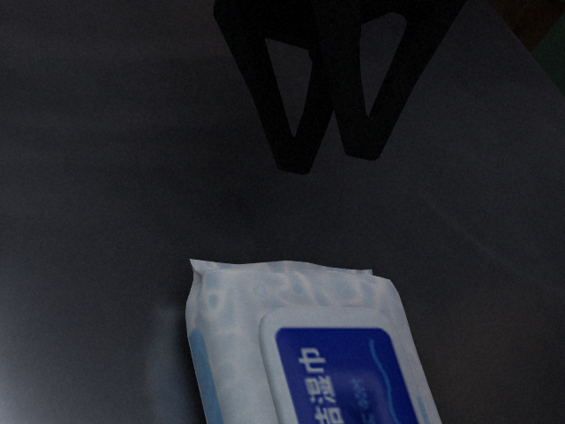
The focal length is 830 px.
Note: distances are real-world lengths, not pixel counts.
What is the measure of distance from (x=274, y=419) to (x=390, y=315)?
0.247ft

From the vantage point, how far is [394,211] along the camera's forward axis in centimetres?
43.6

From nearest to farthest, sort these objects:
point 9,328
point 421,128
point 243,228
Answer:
point 9,328, point 243,228, point 421,128

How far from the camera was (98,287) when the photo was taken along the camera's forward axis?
1.046 feet

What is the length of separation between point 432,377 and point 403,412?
0.243ft

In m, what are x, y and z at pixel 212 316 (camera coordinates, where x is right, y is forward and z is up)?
(-0.025, 0.299, -0.038)

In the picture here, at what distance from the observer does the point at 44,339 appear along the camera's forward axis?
0.294 m

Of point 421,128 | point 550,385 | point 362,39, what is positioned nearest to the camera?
point 550,385

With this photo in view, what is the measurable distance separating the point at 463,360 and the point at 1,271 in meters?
0.210

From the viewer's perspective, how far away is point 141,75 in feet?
1.354

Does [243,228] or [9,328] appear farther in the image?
[243,228]

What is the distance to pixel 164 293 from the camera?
1.088 feet

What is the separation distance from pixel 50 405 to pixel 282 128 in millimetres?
142

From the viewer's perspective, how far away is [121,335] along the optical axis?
31.0 centimetres

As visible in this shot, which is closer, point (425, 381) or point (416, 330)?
point (425, 381)

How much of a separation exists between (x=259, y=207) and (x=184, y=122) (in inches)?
2.25

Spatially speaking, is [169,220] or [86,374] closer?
[86,374]

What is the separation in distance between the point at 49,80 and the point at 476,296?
9.16 inches

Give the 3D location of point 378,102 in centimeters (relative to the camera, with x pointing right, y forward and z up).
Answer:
(3.6, 31.4, 4.2)

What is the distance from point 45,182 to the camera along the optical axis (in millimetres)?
340

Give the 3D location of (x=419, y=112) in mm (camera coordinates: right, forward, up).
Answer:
(85, 513, 61)

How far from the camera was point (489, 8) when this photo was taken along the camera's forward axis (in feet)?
2.191

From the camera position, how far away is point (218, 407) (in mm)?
286
